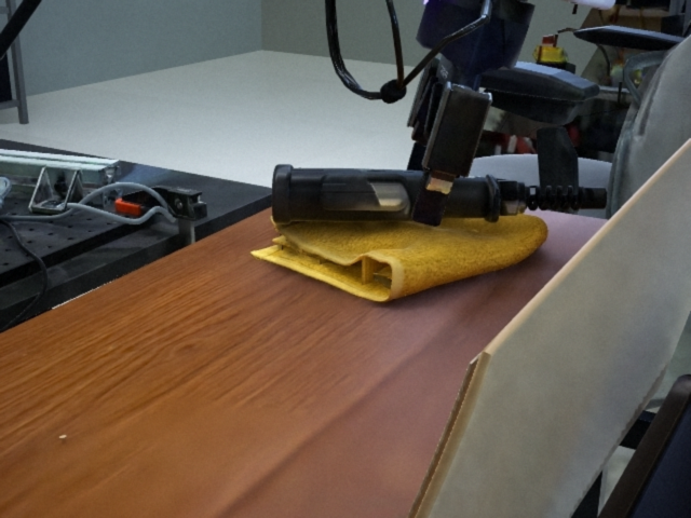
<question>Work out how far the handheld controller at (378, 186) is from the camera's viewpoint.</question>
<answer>70.8 centimeters</answer>
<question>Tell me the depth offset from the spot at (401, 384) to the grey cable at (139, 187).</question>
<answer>37.3 centimeters</answer>
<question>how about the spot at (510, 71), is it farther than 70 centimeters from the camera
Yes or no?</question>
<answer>yes</answer>
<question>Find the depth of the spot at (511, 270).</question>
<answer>71.6 centimeters</answer>
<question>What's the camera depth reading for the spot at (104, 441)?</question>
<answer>48.8 centimeters</answer>
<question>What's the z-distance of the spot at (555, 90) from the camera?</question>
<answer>126.3 centimeters</answer>
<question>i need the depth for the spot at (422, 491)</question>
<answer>27.4 centimeters</answer>
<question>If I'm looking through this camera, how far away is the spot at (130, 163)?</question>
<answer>117.5 centimeters</answer>
